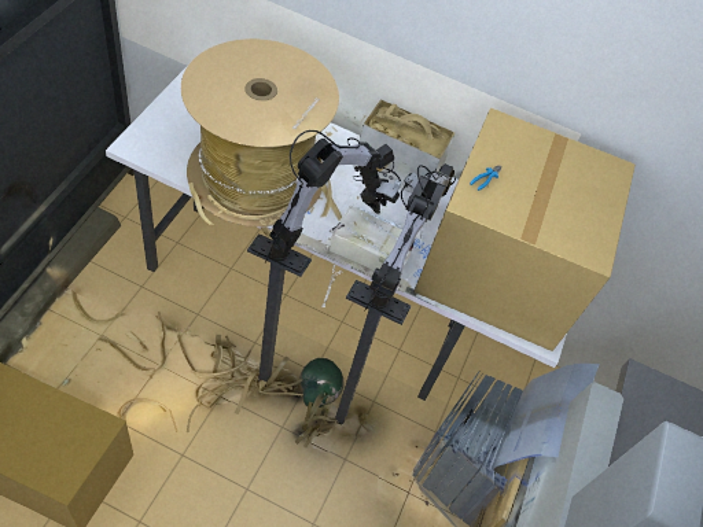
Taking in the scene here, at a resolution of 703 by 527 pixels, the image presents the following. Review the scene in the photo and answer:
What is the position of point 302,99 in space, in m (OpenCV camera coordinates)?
(-0.167, -0.562, 2.515)

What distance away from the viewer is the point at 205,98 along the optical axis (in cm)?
244.9

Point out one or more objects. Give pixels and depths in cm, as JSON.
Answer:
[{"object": "stained white box", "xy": [341, 235], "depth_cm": 260.5}, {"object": "large wire spool", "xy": [257, 88], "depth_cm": 255.1}]

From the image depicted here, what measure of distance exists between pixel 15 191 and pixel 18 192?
2.3 centimetres

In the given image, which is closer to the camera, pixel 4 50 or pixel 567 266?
pixel 567 266

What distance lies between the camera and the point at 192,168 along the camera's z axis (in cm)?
281.5

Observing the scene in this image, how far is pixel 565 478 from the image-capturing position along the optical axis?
2.34 metres

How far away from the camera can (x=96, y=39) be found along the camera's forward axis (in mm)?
3143

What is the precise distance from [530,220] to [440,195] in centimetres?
30.4

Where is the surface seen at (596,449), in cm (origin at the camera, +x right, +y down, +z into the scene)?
(78.9, 59.9, 236.5)

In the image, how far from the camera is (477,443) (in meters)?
2.82

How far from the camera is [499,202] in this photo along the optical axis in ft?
7.57

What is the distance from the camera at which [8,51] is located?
2.60 metres

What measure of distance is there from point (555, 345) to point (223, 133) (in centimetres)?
133.4

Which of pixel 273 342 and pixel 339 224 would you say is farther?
pixel 273 342

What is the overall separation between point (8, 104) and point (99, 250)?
38.96 inches

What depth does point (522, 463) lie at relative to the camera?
273.9 centimetres

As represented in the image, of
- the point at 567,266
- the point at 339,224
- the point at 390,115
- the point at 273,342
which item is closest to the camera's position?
the point at 567,266
